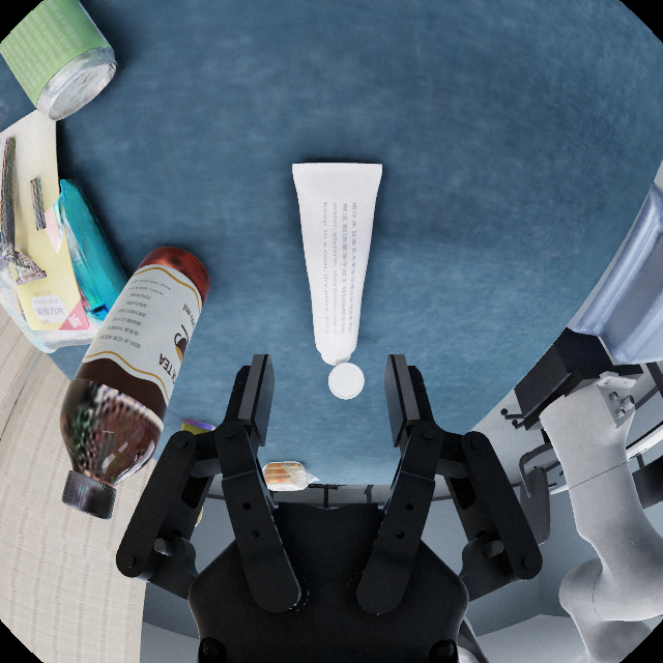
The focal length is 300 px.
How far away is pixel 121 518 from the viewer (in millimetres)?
573

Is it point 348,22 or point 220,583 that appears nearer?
point 220,583

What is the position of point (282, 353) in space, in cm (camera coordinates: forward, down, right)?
(30.9, 2.3, -5.1)

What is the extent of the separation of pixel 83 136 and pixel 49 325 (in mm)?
161

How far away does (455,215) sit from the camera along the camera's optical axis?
0.626ft

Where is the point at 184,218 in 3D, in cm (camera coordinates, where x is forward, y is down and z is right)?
(19.1, -8.2, -10.6)

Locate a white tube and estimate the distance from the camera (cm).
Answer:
(341, 221), 17.7 cm

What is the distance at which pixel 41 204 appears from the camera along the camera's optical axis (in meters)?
0.134

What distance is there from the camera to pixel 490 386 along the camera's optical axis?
0.366 meters

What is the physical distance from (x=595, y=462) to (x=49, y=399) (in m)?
1.175

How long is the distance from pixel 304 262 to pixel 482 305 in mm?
165

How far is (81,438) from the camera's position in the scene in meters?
0.108

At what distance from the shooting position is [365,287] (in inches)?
9.55

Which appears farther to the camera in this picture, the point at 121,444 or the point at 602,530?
the point at 602,530

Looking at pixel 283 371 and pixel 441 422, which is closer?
pixel 283 371

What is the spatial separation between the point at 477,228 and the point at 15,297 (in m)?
0.409

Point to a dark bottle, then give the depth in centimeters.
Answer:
[166, 315], 17.2 centimeters

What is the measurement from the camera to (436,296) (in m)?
0.249

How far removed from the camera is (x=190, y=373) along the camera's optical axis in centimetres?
34.1

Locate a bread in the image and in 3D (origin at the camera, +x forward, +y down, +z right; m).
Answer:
(281, 481), at (0.548, 0.299, -0.100)
